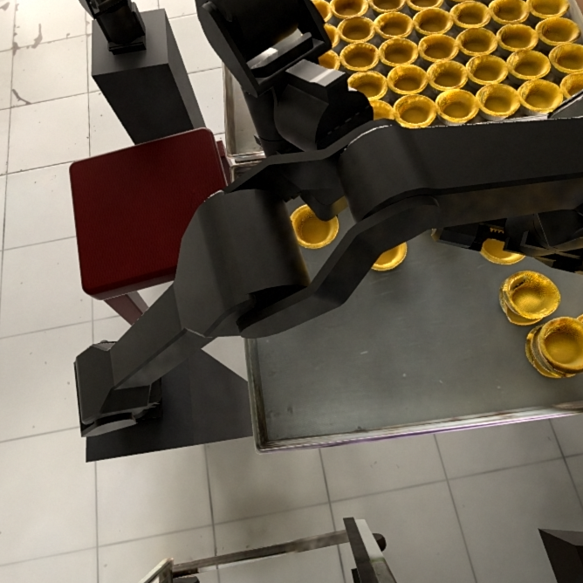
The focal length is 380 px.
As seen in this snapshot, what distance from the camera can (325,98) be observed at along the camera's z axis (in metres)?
0.28

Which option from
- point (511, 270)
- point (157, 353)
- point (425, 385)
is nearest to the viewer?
point (157, 353)

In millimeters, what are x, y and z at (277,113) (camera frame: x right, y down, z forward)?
(-11, -146, 320)

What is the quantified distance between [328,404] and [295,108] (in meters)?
0.33

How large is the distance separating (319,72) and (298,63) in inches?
1.09

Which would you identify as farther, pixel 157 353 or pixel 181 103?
pixel 181 103

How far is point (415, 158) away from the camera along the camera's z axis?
0.563 ft

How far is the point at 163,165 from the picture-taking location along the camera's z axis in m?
0.72

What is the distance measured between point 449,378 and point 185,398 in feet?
1.11

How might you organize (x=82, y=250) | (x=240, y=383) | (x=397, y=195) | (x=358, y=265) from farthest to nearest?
(x=240, y=383)
(x=82, y=250)
(x=358, y=265)
(x=397, y=195)

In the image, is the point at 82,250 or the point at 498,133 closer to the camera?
the point at 498,133

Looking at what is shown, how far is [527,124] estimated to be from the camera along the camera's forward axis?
20.1 centimetres

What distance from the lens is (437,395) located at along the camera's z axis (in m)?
0.46

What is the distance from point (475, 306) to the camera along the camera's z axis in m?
0.50

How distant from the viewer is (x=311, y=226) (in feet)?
1.69

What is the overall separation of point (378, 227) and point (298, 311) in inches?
2.27

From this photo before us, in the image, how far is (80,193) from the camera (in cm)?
70.6

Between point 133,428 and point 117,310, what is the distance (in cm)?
32.0

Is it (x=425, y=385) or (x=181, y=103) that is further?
(x=181, y=103)

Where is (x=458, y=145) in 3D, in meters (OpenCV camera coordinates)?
(0.079, -0.069, 0.183)

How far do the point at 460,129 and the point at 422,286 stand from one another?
34.3cm

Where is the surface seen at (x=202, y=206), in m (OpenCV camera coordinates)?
(-0.049, -0.047, 0.213)

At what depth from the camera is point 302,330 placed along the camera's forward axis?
19.63 inches
